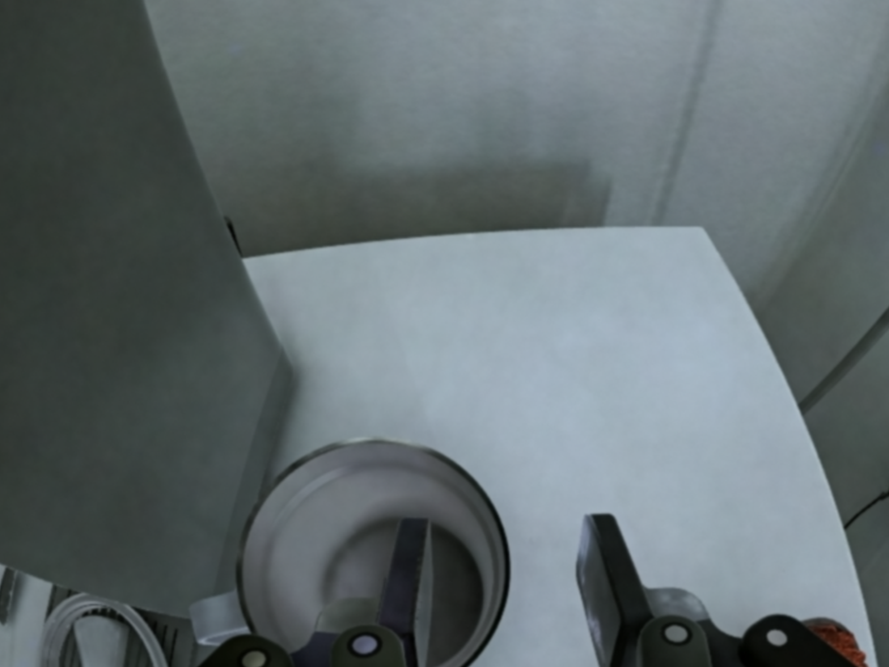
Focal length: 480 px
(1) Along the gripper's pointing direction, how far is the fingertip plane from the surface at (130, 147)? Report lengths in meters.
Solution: 0.034 m.
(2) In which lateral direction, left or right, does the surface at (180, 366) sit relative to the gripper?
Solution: Left.
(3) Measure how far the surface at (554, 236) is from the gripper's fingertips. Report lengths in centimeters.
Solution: 28.6 cm.
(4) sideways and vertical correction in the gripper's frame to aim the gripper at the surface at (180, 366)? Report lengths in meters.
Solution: Left 0.122 m, up 0.028 m.
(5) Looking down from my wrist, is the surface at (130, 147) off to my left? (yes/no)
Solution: Yes.
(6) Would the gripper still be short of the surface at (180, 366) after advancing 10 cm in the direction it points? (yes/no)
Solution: No.
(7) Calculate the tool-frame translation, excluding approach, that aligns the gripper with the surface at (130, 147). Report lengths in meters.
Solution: Left 0.118 m, up 0.110 m.
